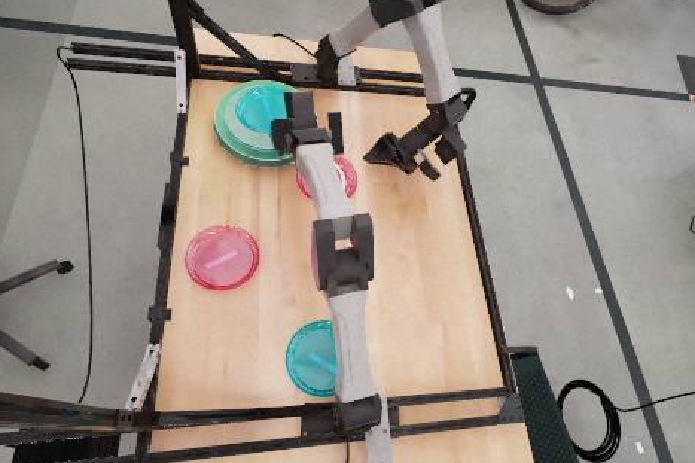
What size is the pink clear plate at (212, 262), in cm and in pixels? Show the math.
Actual size ~ 16.0 cm
Edges: (184, 258), (260, 258)
Size in the image = 260 - 184 = 76 px
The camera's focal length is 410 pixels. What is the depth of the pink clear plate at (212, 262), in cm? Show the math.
Distance from the camera = focal length * actual size / size in the image = 410 * 16.0 / 76 = 86.3 cm
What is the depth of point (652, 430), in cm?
182.1
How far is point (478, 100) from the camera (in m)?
2.50
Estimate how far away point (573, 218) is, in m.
2.25
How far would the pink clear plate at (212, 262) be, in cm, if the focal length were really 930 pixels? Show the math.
Distance from the camera = focal length * actual size / size in the image = 930 * 16.0 / 76 = 195.8 cm
